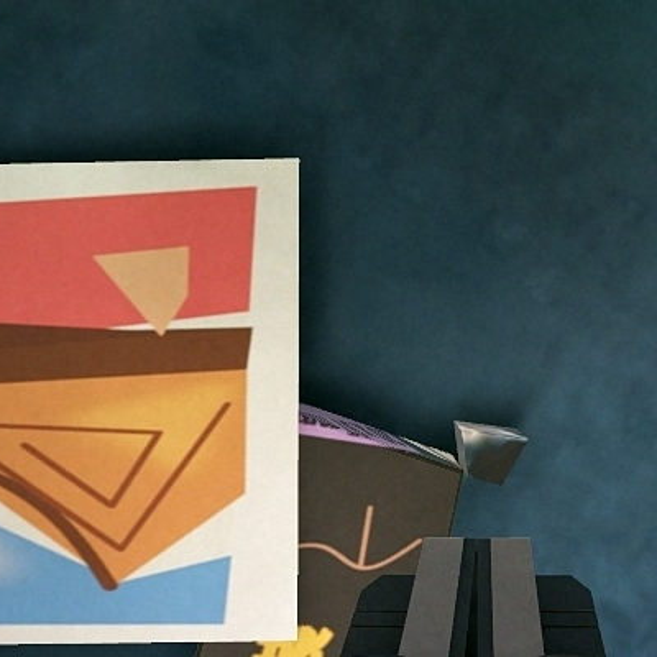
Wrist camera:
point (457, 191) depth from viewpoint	26.3 cm.
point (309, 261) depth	25.9 cm.
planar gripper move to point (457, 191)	Left: 0.7 cm / up: 4.5 cm.
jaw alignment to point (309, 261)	Left: 3.8 cm / up: 3.1 cm.
